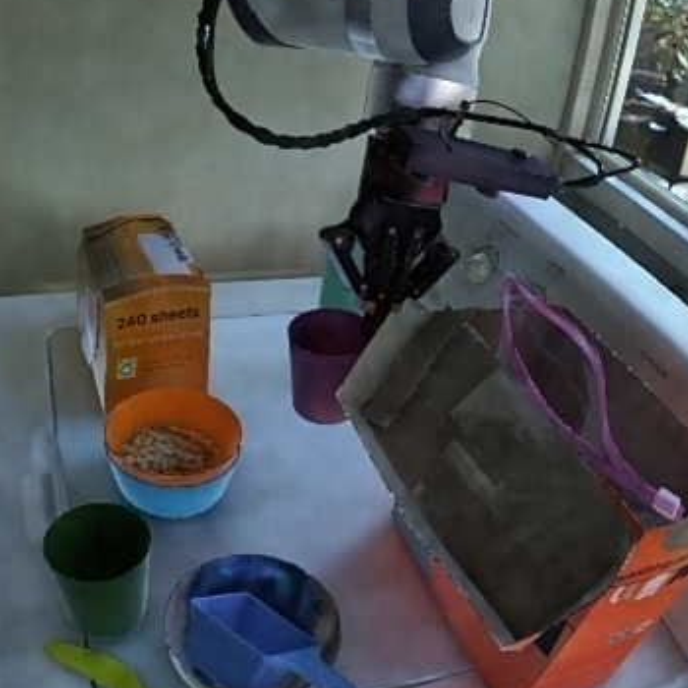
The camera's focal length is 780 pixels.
<question>As seen in the photo, which lies farther from the camera: the blue bowl near (166,496) or the orange detergent box near (533,543)? Answer in a sentence.</question>
<answer>When the blue bowl near (166,496) and the orange detergent box near (533,543) are compared by camera distance, the farther is the blue bowl.</answer>
<question>Distance of the spot at (653,415) from camera < 43 in? (yes/no)</question>
<answer>yes</answer>
<question>What is the true 3D distance from the orange detergent box near (533,543) to the blue scoop near (240,655)? Reply in plain English.</question>
<answer>Straight-line distance, the orange detergent box near (533,543) to the blue scoop near (240,655): 7.8 in.</answer>
<question>I'd like the distance from the camera to the orange bowl near (122,419). Answer in a sentence.</question>
<answer>The orange bowl near (122,419) appears at a camera distance of 26.3 in.</answer>
<question>Camera distance of the green cup near (109,541)? Answer in a sentence.</question>
<answer>The picture puts the green cup near (109,541) at a depth of 21.8 in.</answer>
<question>If I drew a straight line from the orange bowl near (122,419) to the spot at (455,417), how long would it be? Answer in a sentence.</question>
<answer>The distance separating the orange bowl near (122,419) and the spot at (455,417) is roughly 12.1 in.</answer>
